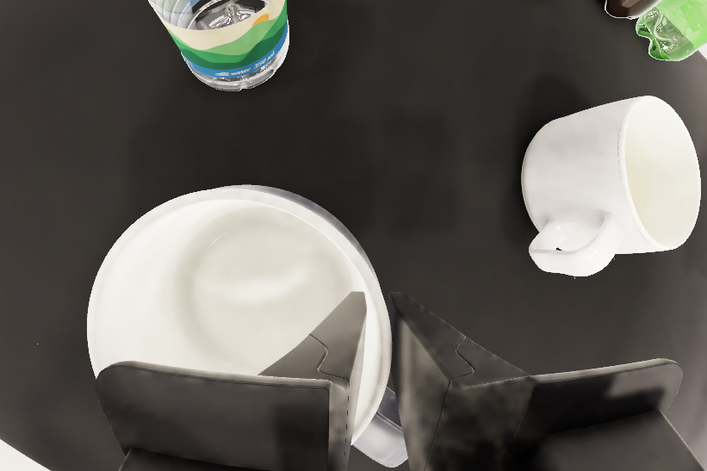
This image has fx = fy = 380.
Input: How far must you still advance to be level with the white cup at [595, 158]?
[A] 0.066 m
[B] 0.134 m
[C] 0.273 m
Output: [A]
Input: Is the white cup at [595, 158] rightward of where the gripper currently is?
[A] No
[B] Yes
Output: [B]
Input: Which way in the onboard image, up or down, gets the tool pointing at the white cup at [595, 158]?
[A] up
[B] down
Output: [A]
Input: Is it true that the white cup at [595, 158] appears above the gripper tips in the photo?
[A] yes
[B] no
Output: [A]
